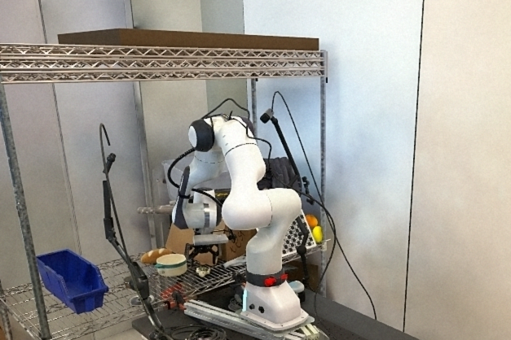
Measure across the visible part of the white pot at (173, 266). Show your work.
Actual size ~ 12.9 cm
Opposite edges: (154, 265), (186, 265)
Size in pixels = 186 - 154 = 32 px
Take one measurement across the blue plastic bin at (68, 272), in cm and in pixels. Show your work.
Actual size ~ 17.9 cm
Opposite edges: (56, 297), (86, 260)
Size in pixels = sqrt((86 - 56)**2 + (297 - 260)**2) = 48 px
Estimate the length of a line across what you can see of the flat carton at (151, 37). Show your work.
Actual size ~ 102.5 cm
Opposite edges: (57, 35), (318, 42)
Size in pixels = sqrt((318 - 57)**2 + (42 - 35)**2) = 261 px
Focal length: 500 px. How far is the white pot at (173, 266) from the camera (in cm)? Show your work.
Distance = focal length * actual size / size in pixels = 500 * 12.9 / 32 = 201.6 cm
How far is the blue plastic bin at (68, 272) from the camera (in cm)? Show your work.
Distance = focal length * actual size / size in pixels = 500 * 17.9 / 48 = 186.5 cm
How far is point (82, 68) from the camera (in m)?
1.508
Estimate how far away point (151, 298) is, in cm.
190.8
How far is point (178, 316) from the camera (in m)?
1.698
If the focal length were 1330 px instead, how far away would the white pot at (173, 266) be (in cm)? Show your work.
Distance = focal length * actual size / size in pixels = 1330 * 12.9 / 32 = 536.2 cm
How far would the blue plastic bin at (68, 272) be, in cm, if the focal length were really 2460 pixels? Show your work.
Distance = focal length * actual size / size in pixels = 2460 * 17.9 / 48 = 917.4 cm
